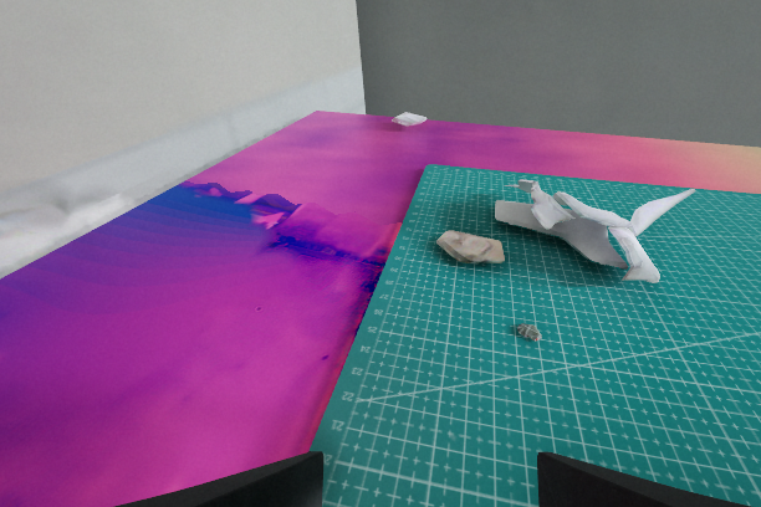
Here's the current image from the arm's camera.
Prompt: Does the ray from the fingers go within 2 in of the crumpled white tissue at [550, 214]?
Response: No.

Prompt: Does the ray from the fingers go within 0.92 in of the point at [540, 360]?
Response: No.

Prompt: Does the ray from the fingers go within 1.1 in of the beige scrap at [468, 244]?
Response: No.

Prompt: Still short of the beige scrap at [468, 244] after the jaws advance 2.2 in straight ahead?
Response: Yes.

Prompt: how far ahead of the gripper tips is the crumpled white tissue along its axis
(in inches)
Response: 4.1

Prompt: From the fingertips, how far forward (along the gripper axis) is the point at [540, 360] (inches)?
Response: 2.7

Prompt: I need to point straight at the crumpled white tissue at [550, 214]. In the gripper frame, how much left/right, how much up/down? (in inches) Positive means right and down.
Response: 2.7, -2.9

